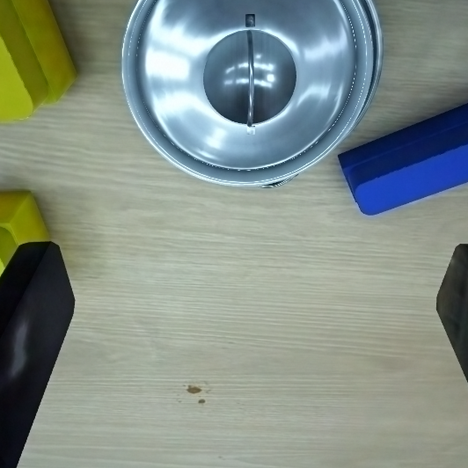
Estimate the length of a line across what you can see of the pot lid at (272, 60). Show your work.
Actual span ≈ 12.0 cm
Endpoints: (120, 60), (373, 60)
Span in the image = 373 - 120 = 253 px
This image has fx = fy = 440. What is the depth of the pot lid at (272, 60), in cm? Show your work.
Depth = focal length × actual span / span in the image = 440 × 12.0 / 253 = 20.9 cm
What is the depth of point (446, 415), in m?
0.511
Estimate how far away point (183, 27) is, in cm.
19.8
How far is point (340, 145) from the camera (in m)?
0.300
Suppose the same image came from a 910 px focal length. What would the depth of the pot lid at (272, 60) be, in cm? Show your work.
Depth = focal length × actual span / span in the image = 910 × 12.0 / 253 = 43.2 cm
